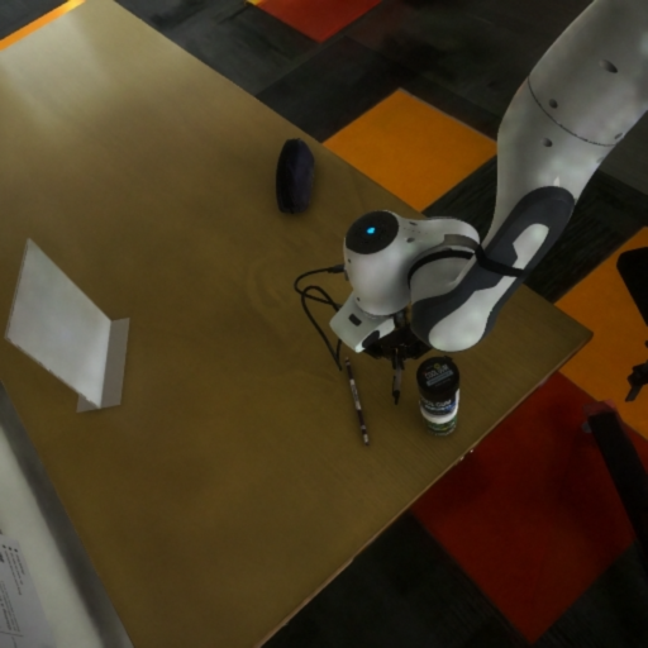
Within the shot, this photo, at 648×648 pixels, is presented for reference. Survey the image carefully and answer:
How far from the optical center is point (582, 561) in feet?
5.018

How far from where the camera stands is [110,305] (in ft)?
4.298

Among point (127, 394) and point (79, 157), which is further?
point (79, 157)

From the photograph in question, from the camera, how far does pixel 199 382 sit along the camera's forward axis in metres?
1.158

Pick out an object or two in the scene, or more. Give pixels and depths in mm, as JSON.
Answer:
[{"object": "dark pouch", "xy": [300, 158], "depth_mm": 1353}, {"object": "upright sign stand", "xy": [61, 347], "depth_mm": 1084}, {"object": "jar", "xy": [439, 409], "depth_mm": 918}]

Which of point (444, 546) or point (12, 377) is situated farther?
point (444, 546)

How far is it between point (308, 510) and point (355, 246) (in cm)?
47.4

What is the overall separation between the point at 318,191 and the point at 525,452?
951mm

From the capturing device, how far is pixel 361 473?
99.8 centimetres

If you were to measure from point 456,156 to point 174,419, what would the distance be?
1721 millimetres

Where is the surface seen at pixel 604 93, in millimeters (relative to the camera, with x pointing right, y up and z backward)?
(244, 201, -520)

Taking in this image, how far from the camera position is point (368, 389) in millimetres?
1080

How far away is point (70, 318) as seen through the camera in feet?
3.712

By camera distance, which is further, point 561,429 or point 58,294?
point 561,429

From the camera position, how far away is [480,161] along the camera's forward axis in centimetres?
234.4

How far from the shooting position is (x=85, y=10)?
6.784 ft

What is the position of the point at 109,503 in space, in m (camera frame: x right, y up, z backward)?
(-0.380, -0.317, -1.059)

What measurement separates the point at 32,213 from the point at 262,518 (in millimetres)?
1039
